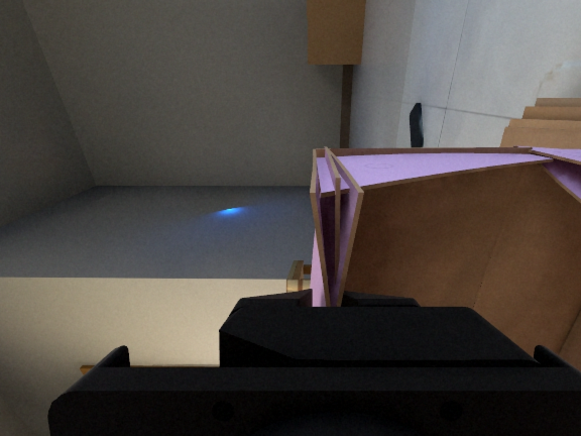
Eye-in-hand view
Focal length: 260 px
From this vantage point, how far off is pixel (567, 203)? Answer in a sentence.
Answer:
In camera coordinates, pixel (567, 203) has a depth of 0.176 m.
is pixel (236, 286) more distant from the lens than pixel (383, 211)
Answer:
yes
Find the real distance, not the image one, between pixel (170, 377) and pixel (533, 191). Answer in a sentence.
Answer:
The distance from pixel (170, 377) to pixel (533, 191) is 0.242 m.
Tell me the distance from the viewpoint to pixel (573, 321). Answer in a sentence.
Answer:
Judging by eye, pixel (573, 321) is 0.221 m from the camera.
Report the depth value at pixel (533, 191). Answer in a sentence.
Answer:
Measured from the camera, pixel (533, 191) is 0.173 m away.
